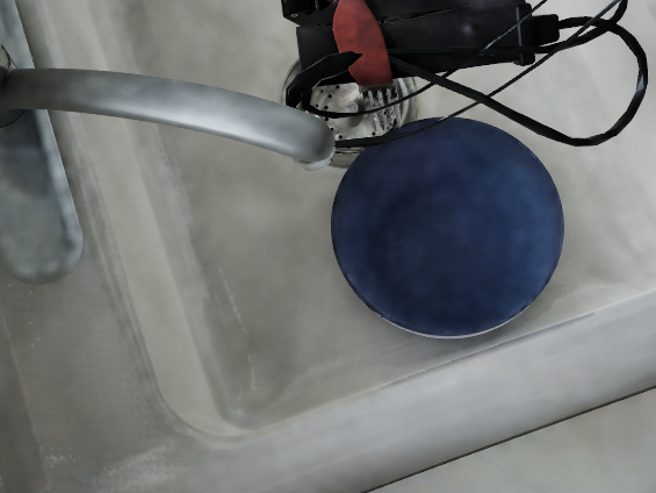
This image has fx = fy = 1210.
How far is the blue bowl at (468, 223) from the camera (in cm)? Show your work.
True span ≈ 17.0 cm
Edges: (340, 269), (558, 194)
Span in pixels = sqrt((558 - 340)^2 + (269 - 194)^2) = 231 px
Depth = focal length * true span / span in pixels = 1210 * 17.0 / 231 = 89.0 cm
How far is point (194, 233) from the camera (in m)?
0.965
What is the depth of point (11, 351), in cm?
75.3
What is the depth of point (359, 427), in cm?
70.9
